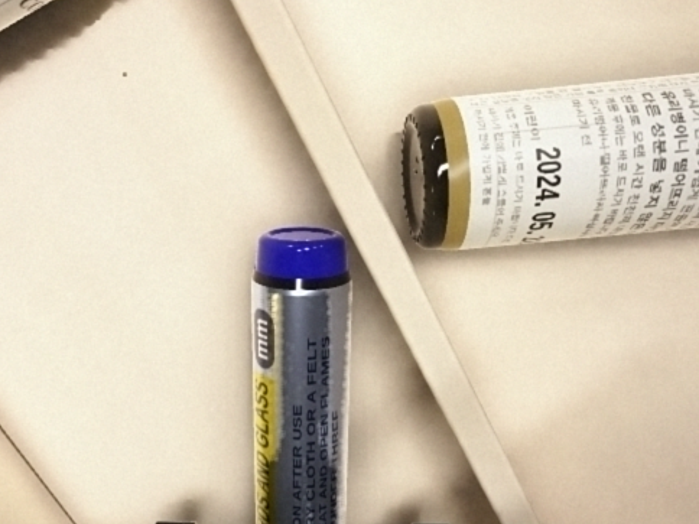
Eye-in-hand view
Could you check if the marker near [317, 367] is closer to the camera than 200mm?
=> Yes
Is the separation between the spot at [371, 124] and the camera under 160mm?
=> Yes
Please tell me the depth of the spot at [383, 136] as seen from the camera. Measure in millimetres.
=> 117mm
Could you estimate how far the spot at [322, 75] is from the camera, in millimetres?
=> 114mm
